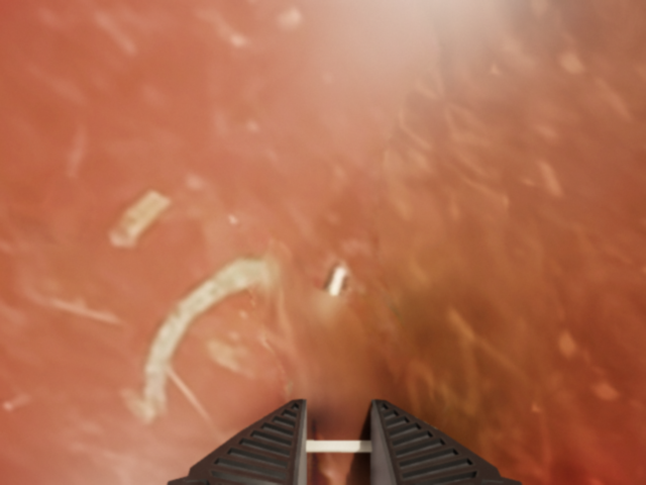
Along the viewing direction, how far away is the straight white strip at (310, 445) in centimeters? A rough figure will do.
15 cm
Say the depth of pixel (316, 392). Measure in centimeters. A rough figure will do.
15 cm
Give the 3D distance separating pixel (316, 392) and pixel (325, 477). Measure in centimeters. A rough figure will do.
3 cm
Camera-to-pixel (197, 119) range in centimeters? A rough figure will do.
14 cm
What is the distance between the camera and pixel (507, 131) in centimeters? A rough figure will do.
14 cm
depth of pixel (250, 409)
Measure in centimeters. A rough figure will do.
15 cm
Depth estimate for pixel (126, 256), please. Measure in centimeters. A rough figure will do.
15 cm
